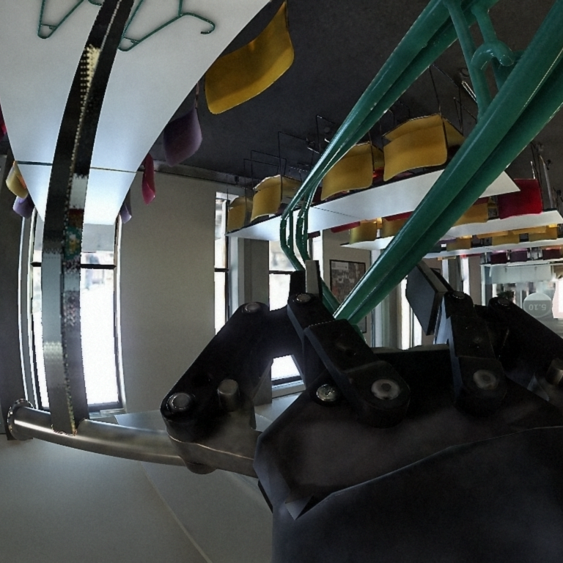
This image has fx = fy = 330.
To be aimed dead at the spot at pixel (65, 279), I should move in my camera view down.
The along-axis distance from the fingertips to the spot at pixel (78, 190) works out to 71 millimeters.
The side offset from the fingertips to the spot at pixel (78, 190) works out to 204 millimeters to the left.
